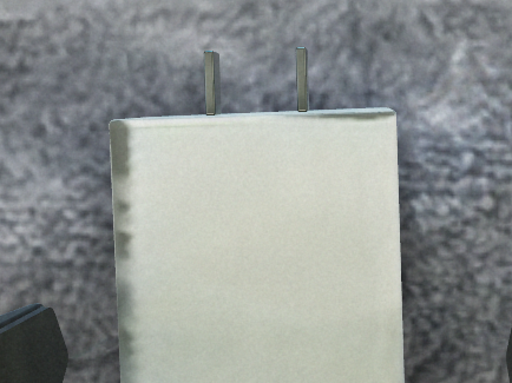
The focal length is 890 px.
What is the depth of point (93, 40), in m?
0.141
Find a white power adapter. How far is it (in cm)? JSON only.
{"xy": [270, 275], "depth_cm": 11.4}
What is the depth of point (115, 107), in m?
0.140
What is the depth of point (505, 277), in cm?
13.7
